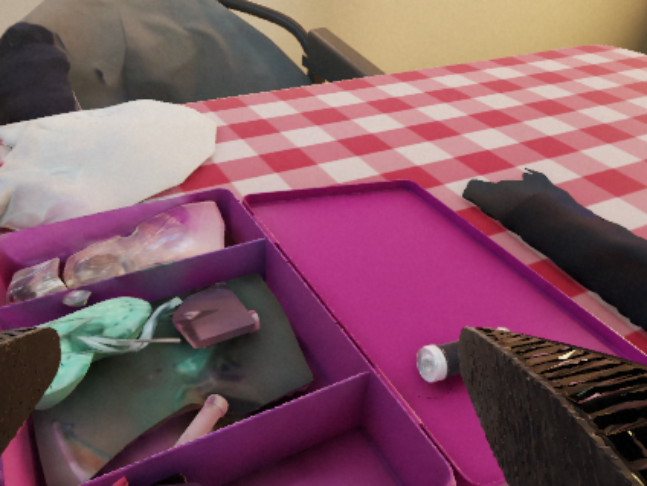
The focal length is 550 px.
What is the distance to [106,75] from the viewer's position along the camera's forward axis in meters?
1.093

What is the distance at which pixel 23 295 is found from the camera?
1.100 ft

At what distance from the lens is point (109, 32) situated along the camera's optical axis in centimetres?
110.0

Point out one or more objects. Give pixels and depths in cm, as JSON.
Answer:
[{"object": "white cloth", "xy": [145, 136], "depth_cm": 53.9}, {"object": "black fabric", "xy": [637, 280], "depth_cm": 39.5}]

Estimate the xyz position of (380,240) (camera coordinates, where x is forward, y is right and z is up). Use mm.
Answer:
(434, 45, 2)

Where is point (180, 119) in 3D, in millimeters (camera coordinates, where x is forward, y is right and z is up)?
(604, -156, 134)

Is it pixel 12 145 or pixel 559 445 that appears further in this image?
pixel 12 145

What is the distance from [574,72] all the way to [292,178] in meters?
0.543

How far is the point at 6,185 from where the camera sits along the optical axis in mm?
447

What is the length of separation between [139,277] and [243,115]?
14.58 inches

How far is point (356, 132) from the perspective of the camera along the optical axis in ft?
2.090

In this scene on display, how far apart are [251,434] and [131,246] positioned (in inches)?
6.89

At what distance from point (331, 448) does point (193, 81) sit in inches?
43.16

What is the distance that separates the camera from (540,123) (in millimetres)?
677

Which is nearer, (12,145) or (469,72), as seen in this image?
(12,145)

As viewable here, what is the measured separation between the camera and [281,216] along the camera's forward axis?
0.443 meters

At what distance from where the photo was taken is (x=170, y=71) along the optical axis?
120.8cm
